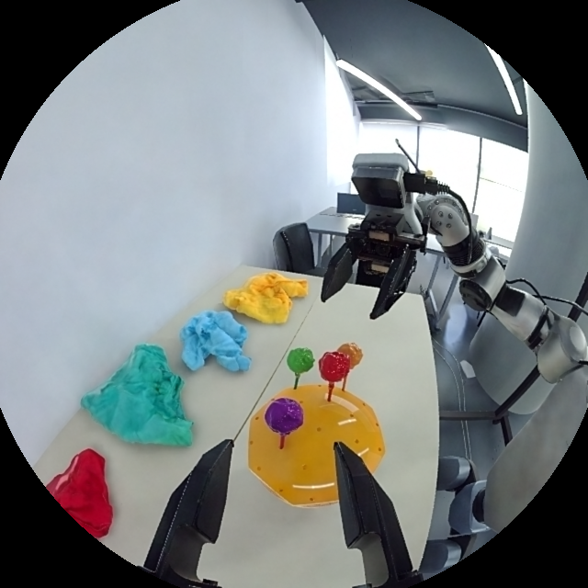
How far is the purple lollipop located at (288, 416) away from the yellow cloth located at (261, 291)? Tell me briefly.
approx 575 mm
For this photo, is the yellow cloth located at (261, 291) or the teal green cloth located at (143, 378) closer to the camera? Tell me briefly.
The closer one is the teal green cloth.
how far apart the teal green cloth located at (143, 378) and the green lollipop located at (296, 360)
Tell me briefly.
Looks like 407 mm.
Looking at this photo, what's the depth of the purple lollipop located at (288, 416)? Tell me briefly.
The purple lollipop located at (288, 416) sits about 125 mm away.
